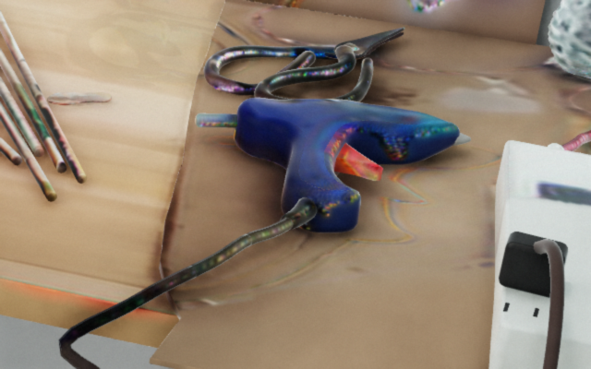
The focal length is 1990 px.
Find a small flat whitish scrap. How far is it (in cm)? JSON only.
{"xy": [62, 100], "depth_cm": 102.6}
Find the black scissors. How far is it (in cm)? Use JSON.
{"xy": [216, 80], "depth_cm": 106.0}
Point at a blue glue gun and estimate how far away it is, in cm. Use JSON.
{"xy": [308, 132], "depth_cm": 97.5}
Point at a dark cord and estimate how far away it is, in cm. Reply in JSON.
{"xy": [173, 278], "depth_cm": 85.2}
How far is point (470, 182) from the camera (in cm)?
100.7
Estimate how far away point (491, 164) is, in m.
1.03
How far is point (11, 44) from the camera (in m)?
1.07
